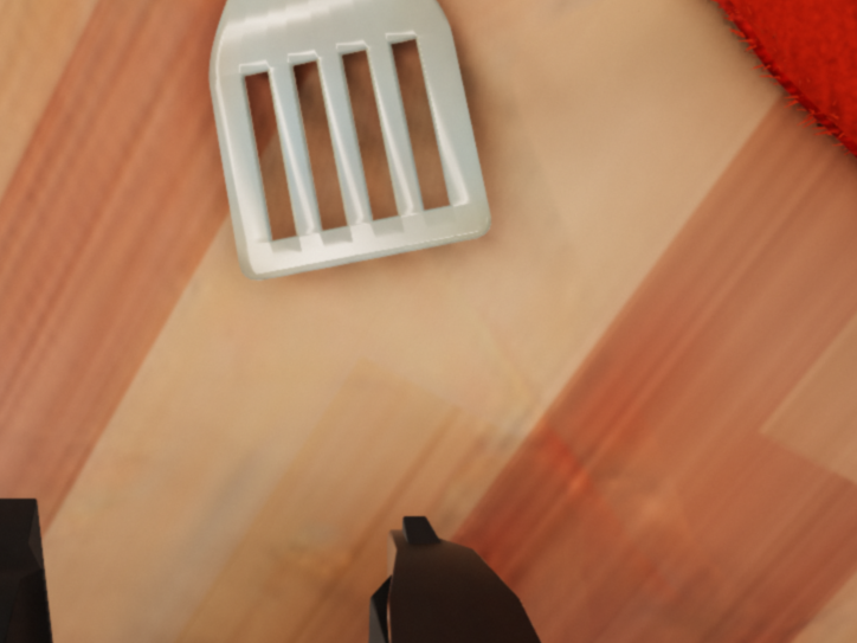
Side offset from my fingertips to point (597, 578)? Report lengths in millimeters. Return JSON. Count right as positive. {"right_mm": 58}
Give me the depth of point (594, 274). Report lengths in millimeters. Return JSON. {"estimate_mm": 208}
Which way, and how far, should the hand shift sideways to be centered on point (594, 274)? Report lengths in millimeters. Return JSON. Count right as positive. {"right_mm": 52}
